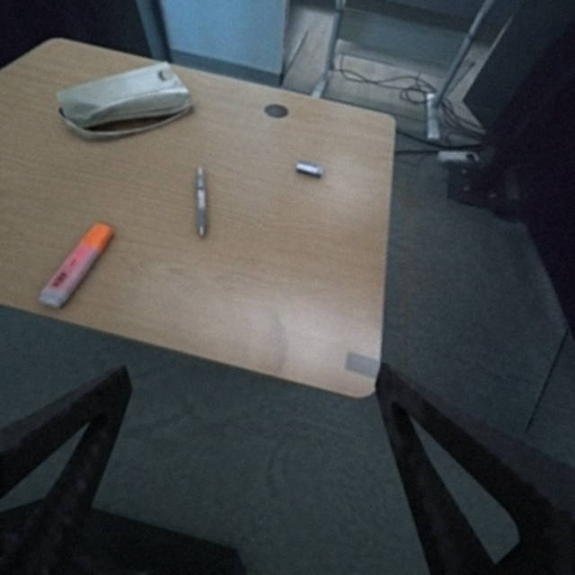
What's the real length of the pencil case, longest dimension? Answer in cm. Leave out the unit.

21.6

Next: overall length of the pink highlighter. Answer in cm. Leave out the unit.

12.2

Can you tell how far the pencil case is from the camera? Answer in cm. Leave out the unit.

47.3

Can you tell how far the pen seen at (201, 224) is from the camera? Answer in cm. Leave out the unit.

38.3

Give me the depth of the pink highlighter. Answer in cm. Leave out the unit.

33.5

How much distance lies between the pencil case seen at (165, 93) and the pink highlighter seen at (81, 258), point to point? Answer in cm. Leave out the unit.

34.0

